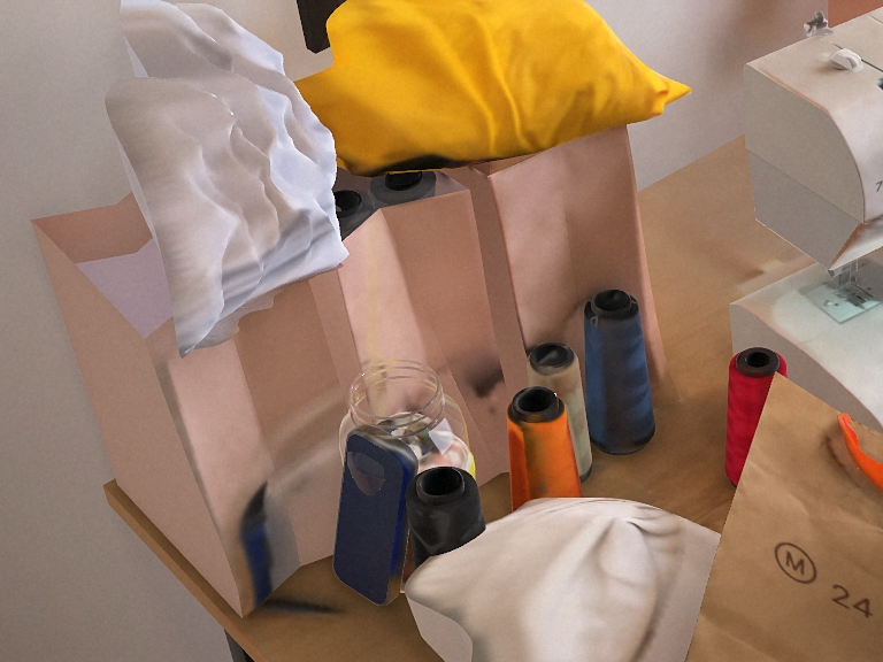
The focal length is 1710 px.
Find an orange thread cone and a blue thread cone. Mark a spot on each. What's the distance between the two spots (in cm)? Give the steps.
Orange thread cone: pixel (545, 439), depth ≈ 122.0 cm
Blue thread cone: pixel (607, 417), depth ≈ 131.7 cm
Gap in the image plane ≈ 5.5 cm
Depth gap = 131.7 - 122.0 = 9.7 cm
Total distance = sqrt(gap in the image plane^2 + depth gap^2) = sqrt(5.5^2 + 9.7^2) = 11.2 cm
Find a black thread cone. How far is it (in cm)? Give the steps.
Location: (431, 502)
Edges: (434, 467), (451, 551)
Size in the image = sqrt((451 - 434)^2 + (551 - 467)^2) = 86 px
Actual size ≈ 5.8 cm
Depth = focal length * actual size / size in the image = 1710 * 5.8 / 86 = 115.3 cm
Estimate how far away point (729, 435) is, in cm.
127.1
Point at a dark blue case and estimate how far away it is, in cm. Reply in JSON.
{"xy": [384, 515], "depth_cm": 119.4}
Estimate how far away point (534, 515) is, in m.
1.166
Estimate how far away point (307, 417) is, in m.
1.213
